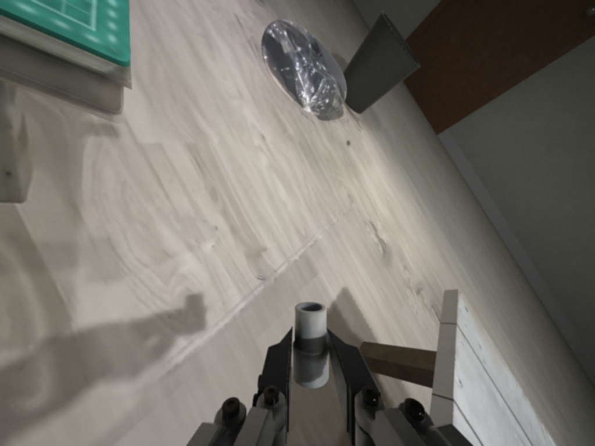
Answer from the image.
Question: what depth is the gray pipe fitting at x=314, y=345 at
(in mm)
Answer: 111 millimeters

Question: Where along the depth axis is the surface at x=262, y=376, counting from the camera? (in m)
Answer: 0.077 meters

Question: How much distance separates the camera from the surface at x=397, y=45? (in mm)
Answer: 659 millimeters

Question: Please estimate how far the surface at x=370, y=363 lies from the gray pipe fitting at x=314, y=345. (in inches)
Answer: 14.0 inches

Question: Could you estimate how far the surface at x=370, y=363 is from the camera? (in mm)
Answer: 369 millimeters

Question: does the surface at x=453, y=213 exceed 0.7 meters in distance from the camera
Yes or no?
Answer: yes

